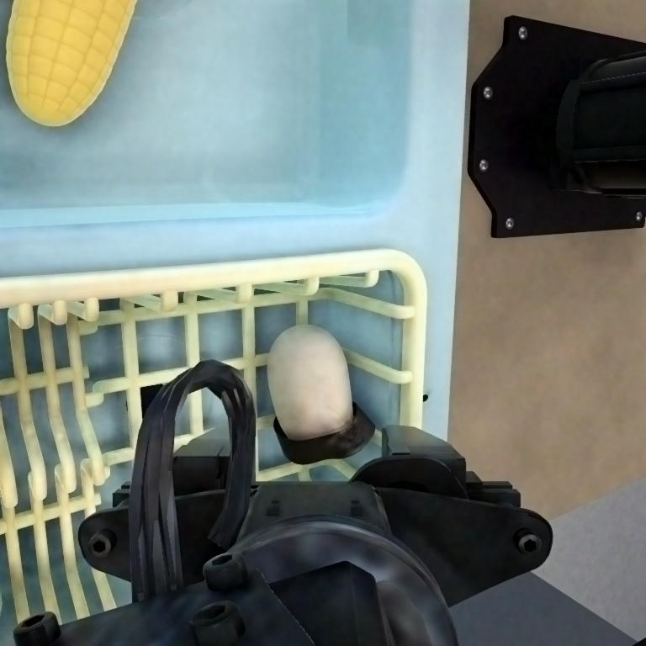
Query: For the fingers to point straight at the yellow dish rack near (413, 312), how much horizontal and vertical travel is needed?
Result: 36 mm to the right; 46 mm up
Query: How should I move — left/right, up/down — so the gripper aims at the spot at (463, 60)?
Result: 54 mm to the right; 140 mm up
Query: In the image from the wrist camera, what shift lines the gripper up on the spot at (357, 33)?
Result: 15 mm to the right; 154 mm up
